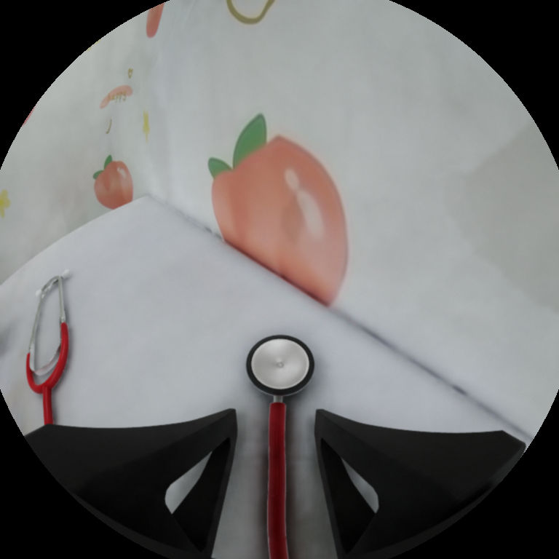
### Work out how far the red stethoscope near x=60, y=359 is from the camera's viewpoint.
A. 18.2 centimetres B. 8.9 centimetres C. 4.4 centimetres
B.

### how far away is the stethoscope hose near x=277, y=472 from the camera in this shot
A. 11.3 centimetres B. 3.5 centimetres C. 6.3 centimetres D. 2.0 centimetres
C.

### Answer this for the image: the surface at x=288, y=169 closer to the camera than the surface at x=132, y=97?
A. Yes B. No
A.

### From the camera, how far is the surface at x=474, y=341?
A. 10.3 centimetres B. 14.6 centimetres C. 7.2 centimetres
C.

### What's the depth to the surface at x=107, y=221?
A. 16.0 centimetres B. 33.0 centimetres
B.

### Depth estimate for the surface at x=161, y=113, please.
A. 20.9 centimetres B. 38.7 centimetres C. 71.6 centimetres D. 11.3 centimetres
A.

### Would you say the surface at x=363, y=277 sits under 9 centimetres away from the camera?
A. Yes B. No
B.

### Is the surface at x=83, y=319 at less than 8 centimetres from the camera?
A. Yes B. No
B.

